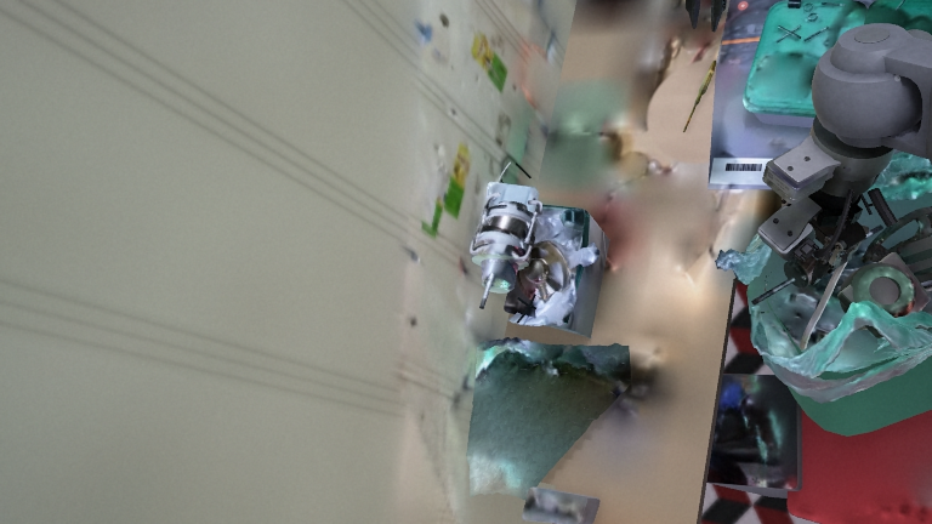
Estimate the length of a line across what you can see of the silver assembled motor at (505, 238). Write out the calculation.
True size ≈ 8.3 cm
Edges: (475, 230), (532, 246)
Size in pixels = √((532 - 475)² + (246 - 230)²) = 59 px
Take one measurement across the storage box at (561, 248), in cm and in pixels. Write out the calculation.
True size ≈ 16.7 cm
Edges: (547, 325), (570, 207)
Size in pixels = √((570 - 547)² + (325 - 207)²) = 120 px
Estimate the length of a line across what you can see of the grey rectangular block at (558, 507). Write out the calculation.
True size ≈ 10.1 cm
Edges: (525, 502), (596, 513)
Size in pixels = √((596 - 525)² + (513 - 502)²) = 72 px
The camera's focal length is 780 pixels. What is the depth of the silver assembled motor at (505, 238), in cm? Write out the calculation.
Depth = focal length · true size / size in pixels = 780 · 8.3 / 59 = 109.7 cm
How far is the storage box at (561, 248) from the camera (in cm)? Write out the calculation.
Depth = focal length · true size / size in pixels = 780 · 16.7 / 120 = 108.5 cm
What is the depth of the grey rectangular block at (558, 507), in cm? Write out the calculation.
Depth = focal length · true size / size in pixels = 780 · 10.1 / 72 = 109.4 cm
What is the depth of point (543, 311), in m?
1.087
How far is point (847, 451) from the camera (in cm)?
106.2
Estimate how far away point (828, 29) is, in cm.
108.2
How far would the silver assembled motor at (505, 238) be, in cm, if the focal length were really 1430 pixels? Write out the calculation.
Depth = focal length · true size / size in pixels = 1430 · 8.3 / 59 = 201.2 cm
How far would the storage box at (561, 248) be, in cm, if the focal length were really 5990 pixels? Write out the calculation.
Depth = focal length · true size / size in pixels = 5990 · 16.7 / 120 = 833.6 cm
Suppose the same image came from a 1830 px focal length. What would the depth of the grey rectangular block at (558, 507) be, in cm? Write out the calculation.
Depth = focal length · true size / size in pixels = 1830 · 10.1 / 72 = 256.7 cm
